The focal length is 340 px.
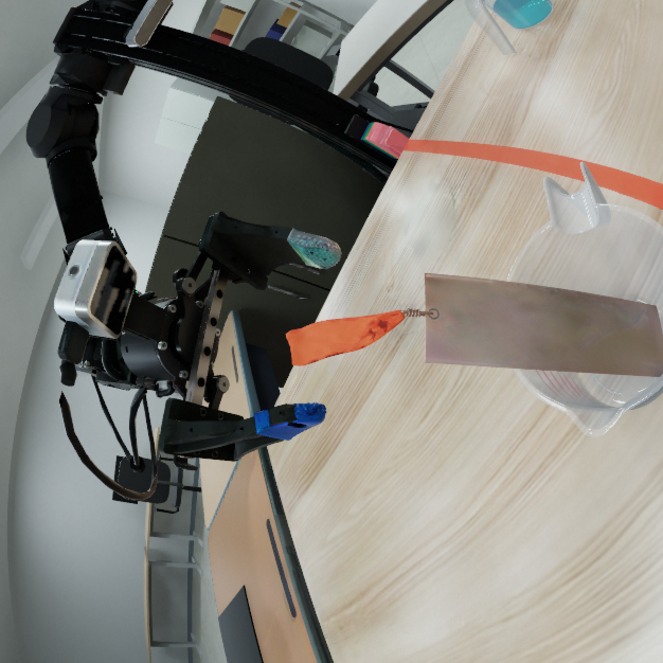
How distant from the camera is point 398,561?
25.7cm

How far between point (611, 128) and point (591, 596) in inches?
13.09

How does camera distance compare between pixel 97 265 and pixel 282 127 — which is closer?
pixel 97 265

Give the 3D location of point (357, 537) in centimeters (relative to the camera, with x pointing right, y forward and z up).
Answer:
(2.8, 31.3, -21.4)

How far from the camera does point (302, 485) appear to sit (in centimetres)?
43.6

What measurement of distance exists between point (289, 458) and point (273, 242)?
0.38 meters

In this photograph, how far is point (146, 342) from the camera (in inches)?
7.74

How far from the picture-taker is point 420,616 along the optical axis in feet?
0.69

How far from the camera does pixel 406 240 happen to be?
15.15 inches

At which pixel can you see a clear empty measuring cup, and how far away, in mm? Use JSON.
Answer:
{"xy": [587, 237], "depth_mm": 136}

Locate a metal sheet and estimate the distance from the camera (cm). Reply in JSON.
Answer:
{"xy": [482, 311], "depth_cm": 14.7}

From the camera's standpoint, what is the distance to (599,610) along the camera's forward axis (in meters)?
0.11

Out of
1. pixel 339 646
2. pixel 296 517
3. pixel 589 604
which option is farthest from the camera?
pixel 296 517

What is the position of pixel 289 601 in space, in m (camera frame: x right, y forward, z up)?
(-0.057, 0.367, -0.369)

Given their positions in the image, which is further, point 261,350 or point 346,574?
point 261,350

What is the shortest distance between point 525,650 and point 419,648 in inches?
4.09

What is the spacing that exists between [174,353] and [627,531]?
0.30 m

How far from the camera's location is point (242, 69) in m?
0.37

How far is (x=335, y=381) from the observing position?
437 mm
